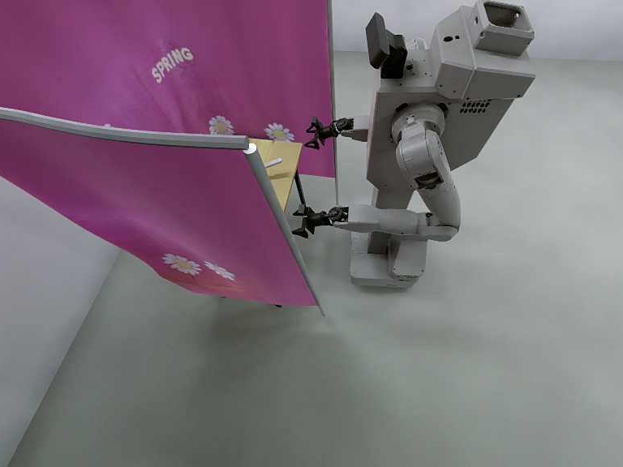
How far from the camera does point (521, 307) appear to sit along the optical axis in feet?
6.278

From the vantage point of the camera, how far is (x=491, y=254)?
2099 millimetres

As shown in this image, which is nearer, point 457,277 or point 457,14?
point 457,14

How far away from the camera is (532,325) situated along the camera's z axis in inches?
73.09

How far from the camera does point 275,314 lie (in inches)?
82.66

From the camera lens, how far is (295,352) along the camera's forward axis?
6.462ft

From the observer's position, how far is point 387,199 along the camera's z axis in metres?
1.247

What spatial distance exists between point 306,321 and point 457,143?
1.599 metres

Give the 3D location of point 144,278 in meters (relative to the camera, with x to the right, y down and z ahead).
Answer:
(-1.399, 0.377, 2.357)

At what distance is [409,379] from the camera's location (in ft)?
5.940

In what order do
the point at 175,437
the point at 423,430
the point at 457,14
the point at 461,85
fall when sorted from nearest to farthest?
the point at 461,85 → the point at 457,14 → the point at 423,430 → the point at 175,437

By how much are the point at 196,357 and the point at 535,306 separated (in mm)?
2506

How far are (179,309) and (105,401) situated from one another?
74.6 cm

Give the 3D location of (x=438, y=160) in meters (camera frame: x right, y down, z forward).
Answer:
(0.353, -0.204, 0.733)

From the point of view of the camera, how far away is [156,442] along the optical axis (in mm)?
1839

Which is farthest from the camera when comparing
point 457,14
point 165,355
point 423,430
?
point 165,355

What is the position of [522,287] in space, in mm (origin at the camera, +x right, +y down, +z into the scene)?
(1594, 402, 1970)

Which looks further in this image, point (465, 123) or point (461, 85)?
point (465, 123)

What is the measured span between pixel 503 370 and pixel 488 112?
178.9 centimetres

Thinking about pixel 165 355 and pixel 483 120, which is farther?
pixel 165 355

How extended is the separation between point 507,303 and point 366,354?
3.635 ft

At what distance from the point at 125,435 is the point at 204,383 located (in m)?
0.583

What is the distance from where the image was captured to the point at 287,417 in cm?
180.7
